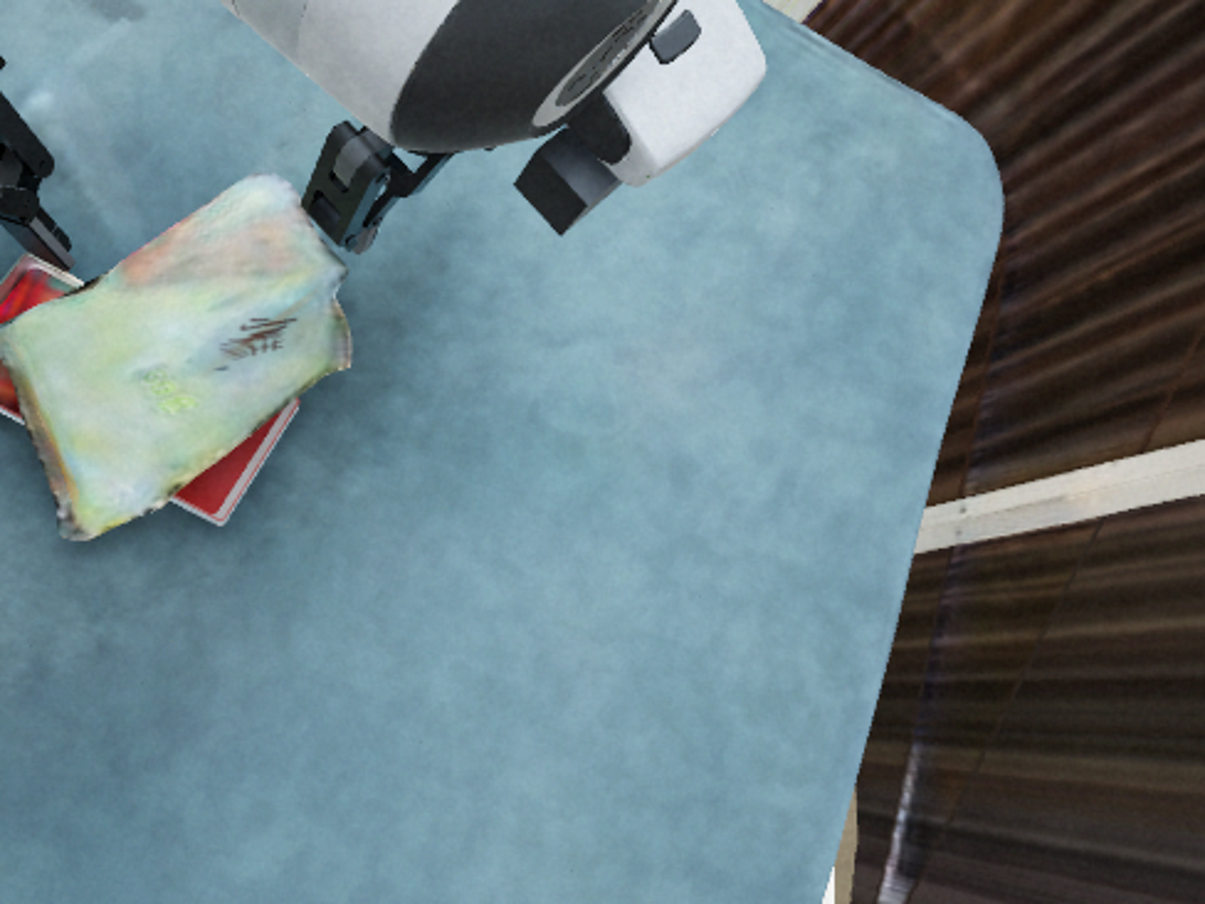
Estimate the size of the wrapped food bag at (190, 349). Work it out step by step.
True size: about 16.9 cm
Opposite edges: (32, 444), (342, 259)
Apparent size = sqrt((342 - 32)^2 + (444 - 259)^2) = 361 px
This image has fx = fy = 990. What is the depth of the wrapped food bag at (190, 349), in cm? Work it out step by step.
Depth = focal length * true size / apparent size = 990 * 16.9 / 361 = 46.3 cm
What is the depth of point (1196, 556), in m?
0.75
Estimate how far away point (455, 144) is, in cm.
22.2
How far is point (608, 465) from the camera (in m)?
0.57
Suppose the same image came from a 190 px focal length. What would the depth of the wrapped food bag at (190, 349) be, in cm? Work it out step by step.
Depth = focal length * true size / apparent size = 190 * 16.9 / 361 = 8.9 cm
